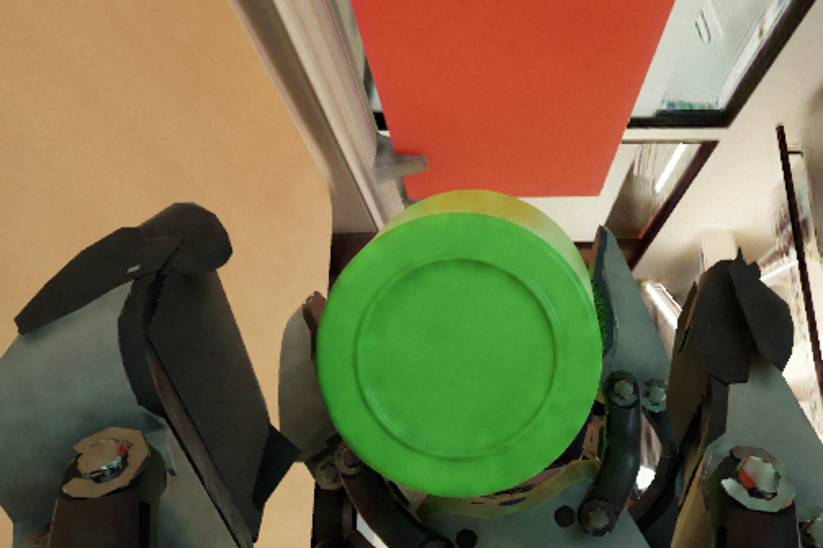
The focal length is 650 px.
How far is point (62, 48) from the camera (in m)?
0.31
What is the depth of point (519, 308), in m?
0.12
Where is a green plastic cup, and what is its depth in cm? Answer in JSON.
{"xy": [491, 314], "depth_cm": 12.1}
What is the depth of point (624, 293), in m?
0.19
